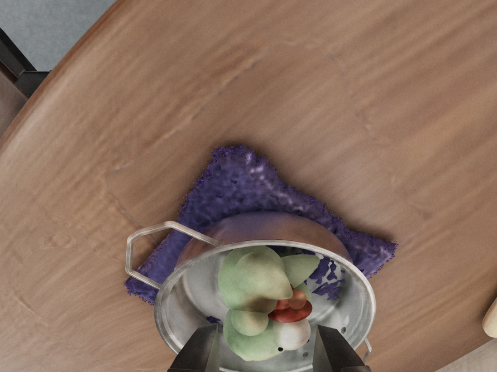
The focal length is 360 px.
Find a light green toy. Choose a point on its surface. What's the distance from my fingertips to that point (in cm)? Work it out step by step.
Where the fingertips would meet: pixel (266, 346), depth ≈ 15.8 cm
Light green toy: pixel (254, 283), depth ≈ 13.9 cm
Forward = object depth - fingertip depth = 13.9 - 15.8 = -1.9 cm
Right of the fingertips ≈ -0.6 cm
Down from the fingertips ≈ -3.5 cm
Total distance = √(forward² + right² + down²) = √((-1.9)² + (-0.6)² + (-3.5)²) = 4.0 cm
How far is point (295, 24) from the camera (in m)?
0.13
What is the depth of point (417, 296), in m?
0.21
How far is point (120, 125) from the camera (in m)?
0.15
